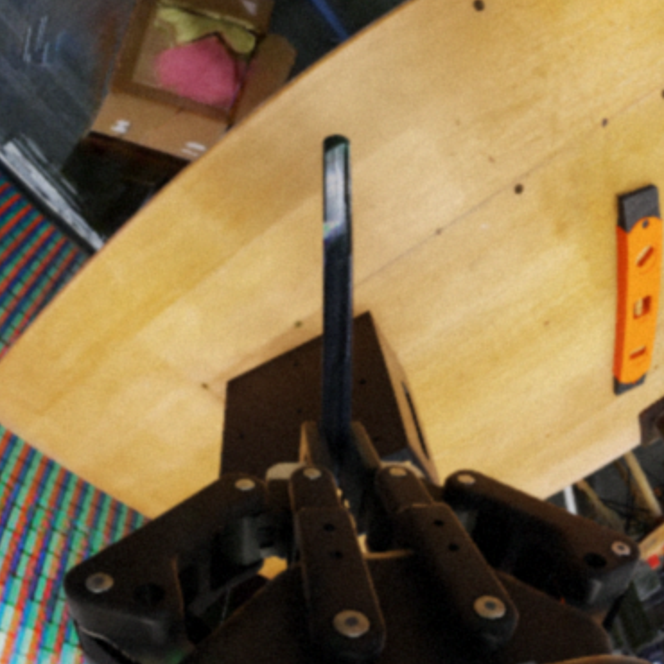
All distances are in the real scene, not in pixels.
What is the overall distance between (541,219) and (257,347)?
0.246m

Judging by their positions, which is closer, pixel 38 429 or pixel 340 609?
pixel 340 609

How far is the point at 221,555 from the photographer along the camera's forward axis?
0.373 ft

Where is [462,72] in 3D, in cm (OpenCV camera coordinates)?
(8.7, -16.4, 25.9)

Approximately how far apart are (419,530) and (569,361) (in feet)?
1.300

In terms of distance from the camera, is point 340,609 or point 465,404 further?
point 465,404

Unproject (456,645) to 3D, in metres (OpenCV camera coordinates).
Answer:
(0.024, 0.054, 0.067)

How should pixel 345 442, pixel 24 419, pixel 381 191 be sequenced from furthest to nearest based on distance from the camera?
pixel 24 419
pixel 381 191
pixel 345 442

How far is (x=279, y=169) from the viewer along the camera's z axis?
0.938ft

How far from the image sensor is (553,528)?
99 millimetres

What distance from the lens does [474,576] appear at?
7.7 centimetres

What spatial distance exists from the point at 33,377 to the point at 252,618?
15.27 inches

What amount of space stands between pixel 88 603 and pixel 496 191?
330 mm

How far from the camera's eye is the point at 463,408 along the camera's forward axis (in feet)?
1.450

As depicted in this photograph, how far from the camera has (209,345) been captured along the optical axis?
1.189 ft

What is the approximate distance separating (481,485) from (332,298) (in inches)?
3.04

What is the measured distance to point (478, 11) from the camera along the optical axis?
0.235 meters

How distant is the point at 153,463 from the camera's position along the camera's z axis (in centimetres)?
44.5

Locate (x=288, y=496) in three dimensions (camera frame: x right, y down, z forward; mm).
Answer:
(-11, 44, 118)

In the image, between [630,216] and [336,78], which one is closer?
[336,78]

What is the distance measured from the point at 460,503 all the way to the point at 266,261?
0.796 feet

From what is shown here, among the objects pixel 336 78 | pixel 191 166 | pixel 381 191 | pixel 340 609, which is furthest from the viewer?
pixel 381 191

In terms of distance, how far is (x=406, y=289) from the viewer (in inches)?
13.89
